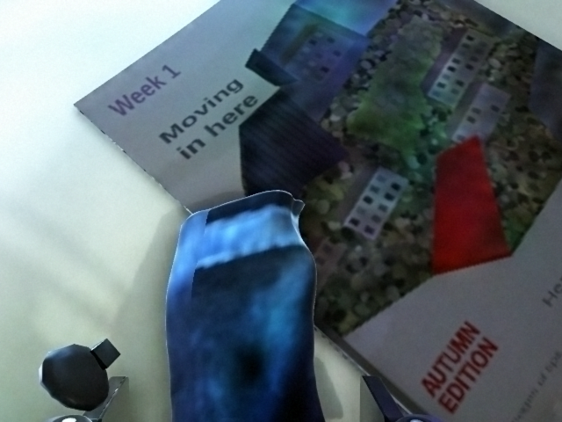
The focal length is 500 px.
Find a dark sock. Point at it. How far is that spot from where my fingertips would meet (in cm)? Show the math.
Where the fingertips would meet: pixel (244, 389), depth ≈ 20.2 cm
Dark sock: pixel (251, 272), depth ≈ 19.1 cm
Forward = object depth - fingertip depth = 19.1 - 20.2 = -1.1 cm
Right of the fingertips ≈ 0.3 cm
Down from the fingertips ≈ -4.8 cm
Total distance = sqrt(forward^2 + right^2 + down^2) = sqrt((-1.1)^2 + 0.3^2 + (-4.8)^2) = 4.9 cm
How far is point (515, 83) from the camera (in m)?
0.28
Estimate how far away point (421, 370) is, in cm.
20.6
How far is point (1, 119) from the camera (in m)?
0.27
